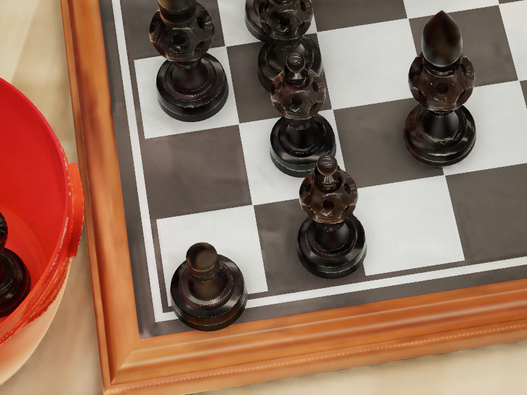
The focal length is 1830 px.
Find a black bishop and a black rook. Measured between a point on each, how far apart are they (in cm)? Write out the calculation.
Black bishop: at (438, 110), depth ≈ 71.7 cm
Black rook: at (193, 73), depth ≈ 75.7 cm
Offset across the image ≈ 9.9 cm
Depth offset = 75.7 − 71.7 = 4.0 cm
Total distance = √(offset across the image² + depth offset²) = √(9.9² + 4.0²) = 10.7 cm
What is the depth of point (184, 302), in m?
0.719
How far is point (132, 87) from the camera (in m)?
0.781
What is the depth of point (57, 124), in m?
0.799
